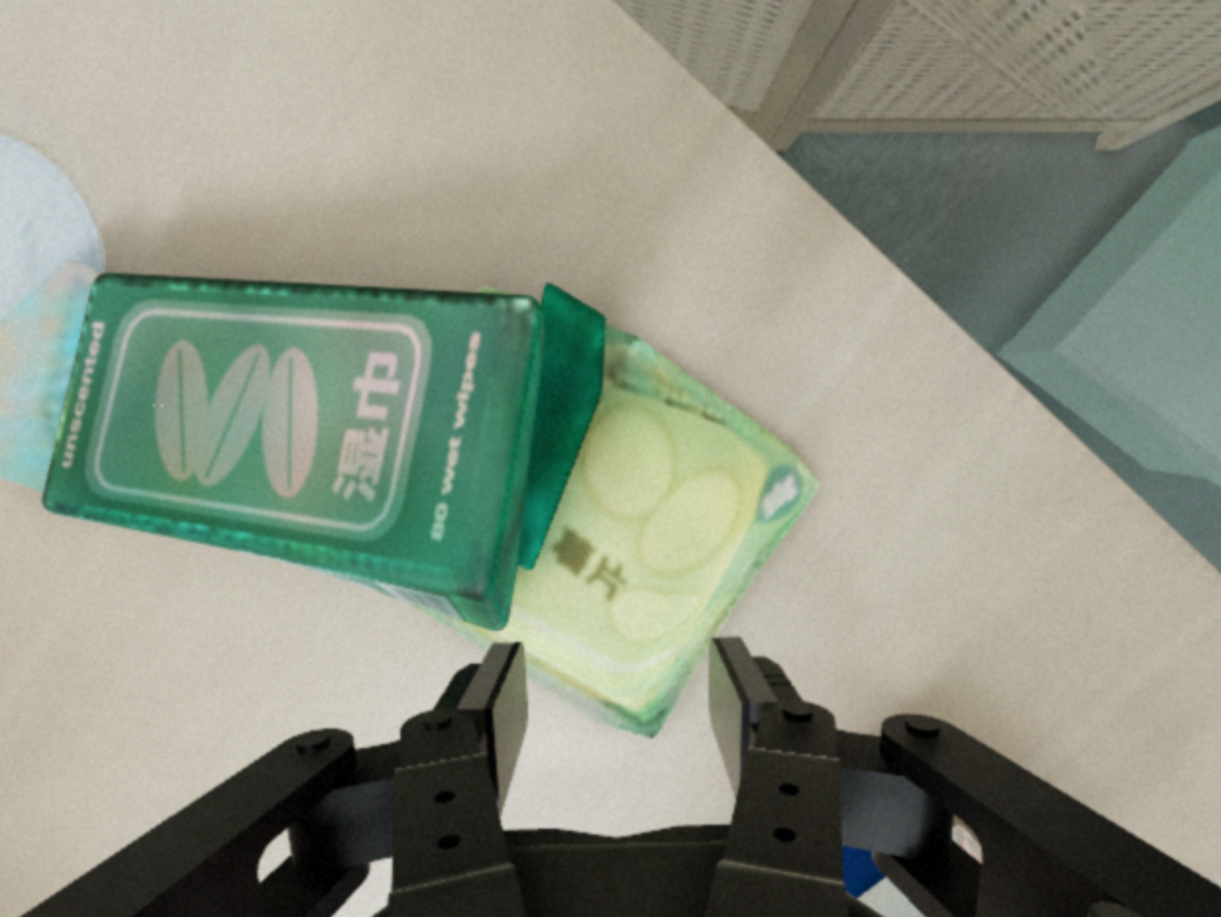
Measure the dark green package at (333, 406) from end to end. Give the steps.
True size ~ 19.3 cm
Endpoints: (1, 318), (570, 470)
Size in the image = sqrt((570 - 1)**2 + (470 - 318)**2) = 589 px
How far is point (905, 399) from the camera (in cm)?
25.1
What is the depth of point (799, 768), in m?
0.085
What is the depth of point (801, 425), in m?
0.253
